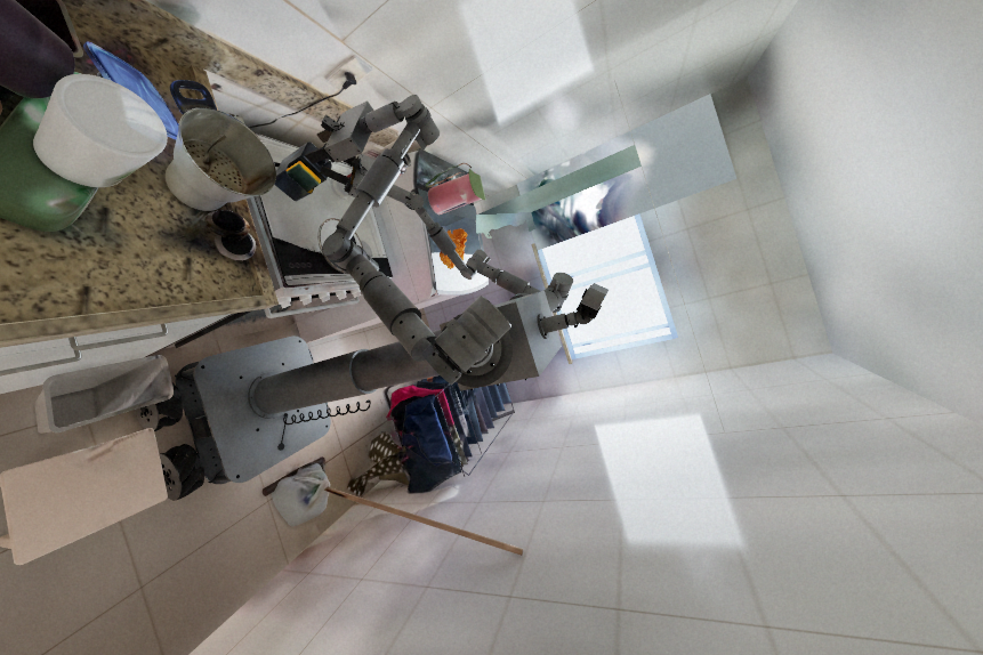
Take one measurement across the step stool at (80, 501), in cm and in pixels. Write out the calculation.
True size ~ 22.7 cm
Edges: (66, 453), (90, 533)
Apparent size = sqrt((90 - 66)**2 + (533 - 453)**2) = 84 px
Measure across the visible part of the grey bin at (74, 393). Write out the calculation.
True size ~ 14.5 cm
Edges: (97, 366), (107, 417)
Apparent size = sqrt((107 - 97)**2 + (417 - 366)**2) = 52 px
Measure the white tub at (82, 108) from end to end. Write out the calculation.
True size ~ 17.4 cm
Edges: (82, 184), (122, 86)
Apparent size = sqrt((122 - 82)**2 + (184 - 86)**2) = 106 px
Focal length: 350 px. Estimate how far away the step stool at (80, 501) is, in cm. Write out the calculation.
Distance from the camera = focal length * true size / apparent size = 350 * 22.7 / 84 = 94.6 cm
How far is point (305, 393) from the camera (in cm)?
125.4
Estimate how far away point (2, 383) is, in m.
0.844
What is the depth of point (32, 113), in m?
0.555
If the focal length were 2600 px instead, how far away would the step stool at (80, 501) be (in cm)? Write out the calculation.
Distance from the camera = focal length * true size / apparent size = 2600 * 22.7 / 84 = 702.6 cm
